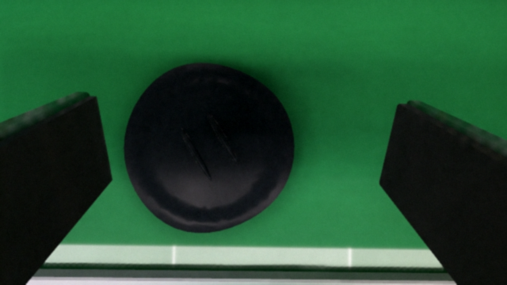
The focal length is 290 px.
Up-down offset from the TCP line to the spot at pixel [65, 6], per the wrist camera? [centimeters]
Answer: Up: 4.1cm
Up-down offset from the TCP line to the spot at pixel [51, 35], per the wrist camera? [centimeters]
Answer: Up: 2.8cm
How much more forward travel do the fingers need to be level with the spot at pixel [51, 35]? [centimeters]
Answer: About 7.4cm
How far does the arm still need to advance before the fingertips are even with the spot at pixel [65, 6]? [centimeters]
Answer: About 8.1cm
How far is the spot at pixel [113, 139] from where the fingertips are? [centimeters]
Answer: About 8.8cm
Sideways distance, fingertips to the spot at pixel [51, 35]? [centimeters]
Answer: Left: 9.9cm
